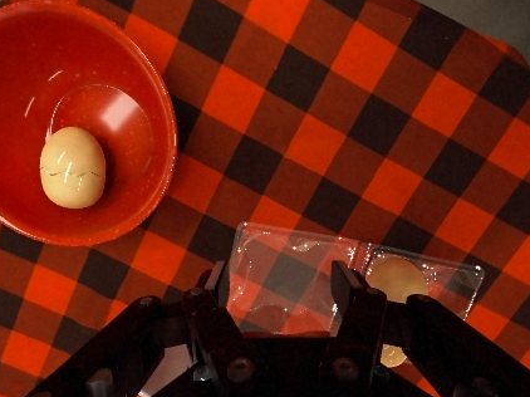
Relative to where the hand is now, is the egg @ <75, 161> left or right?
left
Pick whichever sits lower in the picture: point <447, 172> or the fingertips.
The fingertips are lower in the picture.
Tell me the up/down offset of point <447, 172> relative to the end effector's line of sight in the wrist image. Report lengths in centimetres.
Looks like 5.4 centimetres up.
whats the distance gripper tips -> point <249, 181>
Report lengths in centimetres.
Approximately 11.1 centimetres.
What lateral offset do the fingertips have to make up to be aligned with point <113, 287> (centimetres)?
About 16.0 centimetres to the left.
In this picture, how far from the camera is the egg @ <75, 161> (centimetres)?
Roughly 21.4 centimetres from the viewpoint.
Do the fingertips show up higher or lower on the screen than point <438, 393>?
The fingertips are higher in the picture.
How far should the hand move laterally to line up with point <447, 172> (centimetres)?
Around 15.6 centimetres to the right.
